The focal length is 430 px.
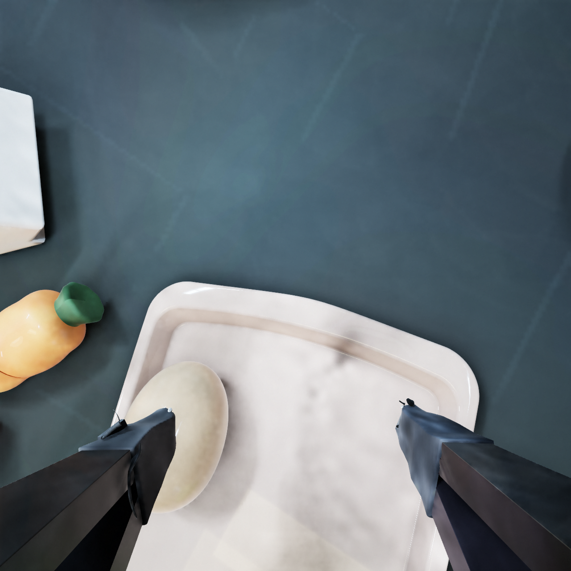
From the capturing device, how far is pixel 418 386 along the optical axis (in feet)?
0.600

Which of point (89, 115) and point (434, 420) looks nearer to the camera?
point (434, 420)

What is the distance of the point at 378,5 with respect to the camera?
0.212 m

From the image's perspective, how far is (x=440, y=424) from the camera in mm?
112

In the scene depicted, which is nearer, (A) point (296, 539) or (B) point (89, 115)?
(A) point (296, 539)

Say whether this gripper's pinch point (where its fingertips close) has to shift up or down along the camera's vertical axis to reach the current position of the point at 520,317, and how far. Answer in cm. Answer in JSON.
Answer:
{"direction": "up", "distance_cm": 2.9}

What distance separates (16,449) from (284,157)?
7.92 inches

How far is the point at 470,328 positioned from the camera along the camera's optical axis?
7.25 inches

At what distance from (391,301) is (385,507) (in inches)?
3.41

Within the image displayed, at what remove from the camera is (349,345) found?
0.602ft

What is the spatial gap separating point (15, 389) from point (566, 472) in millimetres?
259

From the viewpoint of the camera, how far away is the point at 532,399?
176 millimetres

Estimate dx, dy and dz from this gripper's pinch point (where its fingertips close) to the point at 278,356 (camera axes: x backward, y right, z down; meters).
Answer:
(-0.072, -0.003, -0.010)

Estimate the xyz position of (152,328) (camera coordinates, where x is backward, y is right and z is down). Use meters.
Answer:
(-0.199, -0.062, 0.020)

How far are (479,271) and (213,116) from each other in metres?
0.151

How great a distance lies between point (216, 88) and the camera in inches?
8.80

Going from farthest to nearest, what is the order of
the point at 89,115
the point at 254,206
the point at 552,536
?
the point at 89,115 → the point at 254,206 → the point at 552,536

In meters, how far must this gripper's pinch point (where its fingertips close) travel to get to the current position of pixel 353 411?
0.070

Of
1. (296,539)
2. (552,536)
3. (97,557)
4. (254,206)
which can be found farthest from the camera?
(254,206)

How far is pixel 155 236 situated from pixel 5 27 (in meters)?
0.169

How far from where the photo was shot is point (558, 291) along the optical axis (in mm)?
179

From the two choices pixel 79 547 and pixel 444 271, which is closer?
pixel 79 547

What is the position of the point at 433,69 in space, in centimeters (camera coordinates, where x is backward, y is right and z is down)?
(-20.2, 7.0, -10.2)

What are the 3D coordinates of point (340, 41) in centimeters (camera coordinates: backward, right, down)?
(-21.3, 2.7, -12.1)

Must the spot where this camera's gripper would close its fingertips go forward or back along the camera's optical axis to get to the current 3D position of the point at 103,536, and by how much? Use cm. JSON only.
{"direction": "back", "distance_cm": 2.5}

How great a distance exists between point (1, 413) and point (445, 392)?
0.220 metres

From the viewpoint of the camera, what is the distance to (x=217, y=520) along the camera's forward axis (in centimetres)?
19.2
